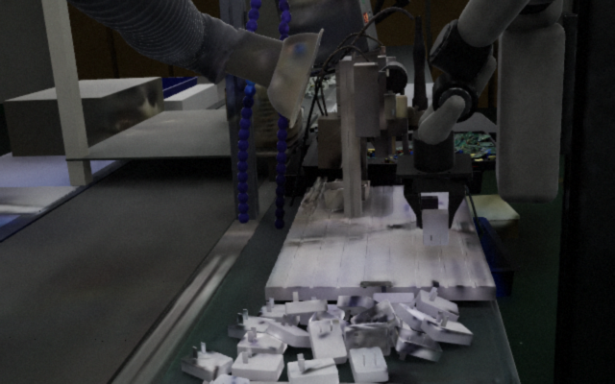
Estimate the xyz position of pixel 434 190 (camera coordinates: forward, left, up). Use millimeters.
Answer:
(927, -174, 2)

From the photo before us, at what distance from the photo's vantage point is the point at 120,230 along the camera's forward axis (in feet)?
4.368

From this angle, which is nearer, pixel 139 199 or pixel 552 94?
pixel 552 94

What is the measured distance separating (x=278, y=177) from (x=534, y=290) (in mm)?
1765

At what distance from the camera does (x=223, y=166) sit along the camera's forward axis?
5.934 feet

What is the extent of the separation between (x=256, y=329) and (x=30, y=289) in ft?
1.455

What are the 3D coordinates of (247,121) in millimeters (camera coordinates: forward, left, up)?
(1245, 110, 129)

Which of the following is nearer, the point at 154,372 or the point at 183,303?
the point at 154,372

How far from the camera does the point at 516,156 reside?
3.560 feet

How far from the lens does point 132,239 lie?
1278 millimetres

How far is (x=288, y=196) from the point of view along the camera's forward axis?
147.7 centimetres

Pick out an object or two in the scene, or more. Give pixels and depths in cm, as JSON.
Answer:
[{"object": "loose plug housing", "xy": [330, 337], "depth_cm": 80.2}, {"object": "white plug housing", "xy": [440, 223], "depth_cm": 98.0}]

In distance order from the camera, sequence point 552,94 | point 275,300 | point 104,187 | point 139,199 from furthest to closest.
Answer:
point 104,187 → point 139,199 → point 552,94 → point 275,300

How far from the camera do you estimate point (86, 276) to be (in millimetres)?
1114

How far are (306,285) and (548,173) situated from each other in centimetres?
44.1

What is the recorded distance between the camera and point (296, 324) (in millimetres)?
889

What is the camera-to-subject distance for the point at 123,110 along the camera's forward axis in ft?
6.986

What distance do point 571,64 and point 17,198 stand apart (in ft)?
4.001
